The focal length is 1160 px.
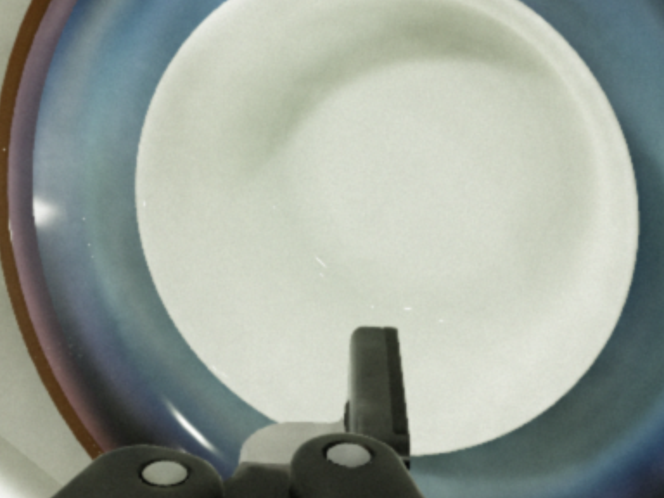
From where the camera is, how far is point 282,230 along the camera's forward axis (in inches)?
12.41

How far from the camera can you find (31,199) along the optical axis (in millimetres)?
327

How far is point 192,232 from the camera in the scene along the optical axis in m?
0.29

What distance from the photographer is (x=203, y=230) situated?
29.4 centimetres

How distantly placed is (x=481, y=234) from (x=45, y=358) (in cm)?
12.9

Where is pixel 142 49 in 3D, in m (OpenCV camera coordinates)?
(-0.052, -0.055, 0.317)

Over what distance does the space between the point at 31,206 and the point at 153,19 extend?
0.06m

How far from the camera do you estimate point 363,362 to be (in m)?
0.15

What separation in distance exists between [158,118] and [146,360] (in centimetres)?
9.9

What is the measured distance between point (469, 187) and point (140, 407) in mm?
120

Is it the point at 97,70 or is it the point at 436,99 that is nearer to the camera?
the point at 436,99

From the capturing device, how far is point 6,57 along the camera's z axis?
34.1cm

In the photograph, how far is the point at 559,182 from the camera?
0.29 m

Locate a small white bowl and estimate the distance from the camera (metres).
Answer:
(517, 256), 0.301 metres

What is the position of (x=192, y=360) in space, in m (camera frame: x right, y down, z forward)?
(-0.041, 0.033, 0.344)

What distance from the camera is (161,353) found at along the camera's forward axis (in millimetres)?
344
